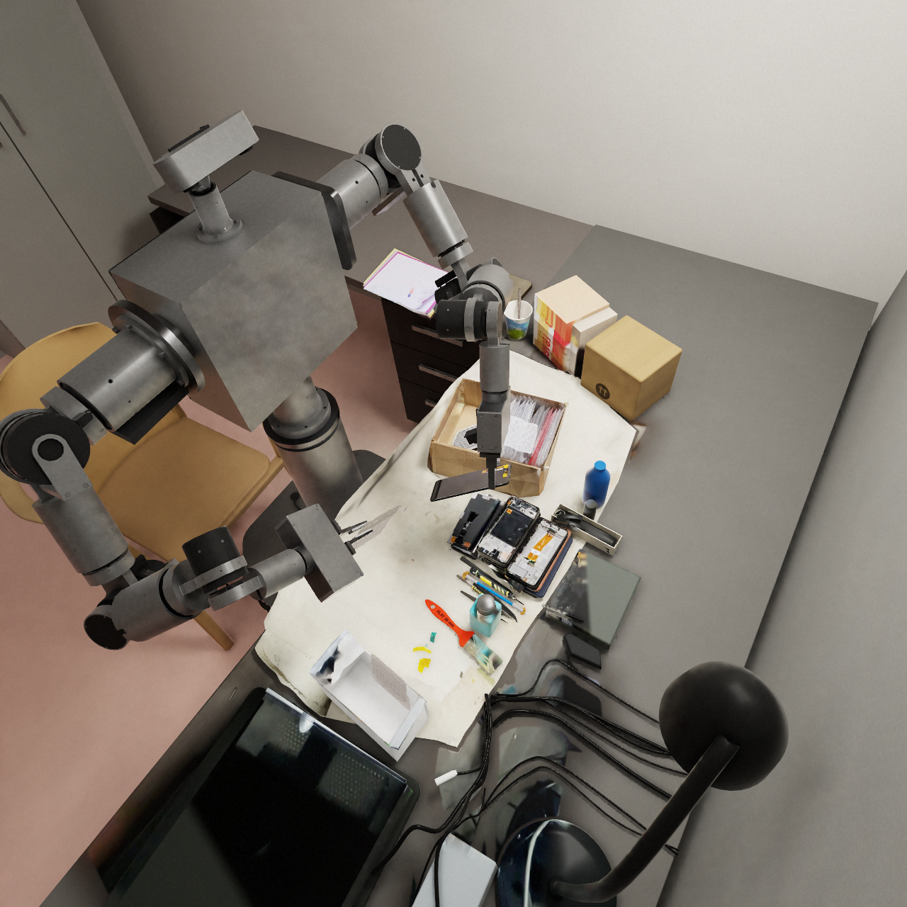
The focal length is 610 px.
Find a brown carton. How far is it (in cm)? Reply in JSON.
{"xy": [621, 370], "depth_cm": 142.8}
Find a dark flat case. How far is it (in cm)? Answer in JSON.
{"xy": [583, 591], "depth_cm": 123.0}
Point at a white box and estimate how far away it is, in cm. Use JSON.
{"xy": [374, 708], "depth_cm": 115.2}
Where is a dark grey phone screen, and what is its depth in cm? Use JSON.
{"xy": [472, 485], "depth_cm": 116.0}
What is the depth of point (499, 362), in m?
1.039
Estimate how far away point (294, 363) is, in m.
1.133
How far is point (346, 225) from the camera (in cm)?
110.1
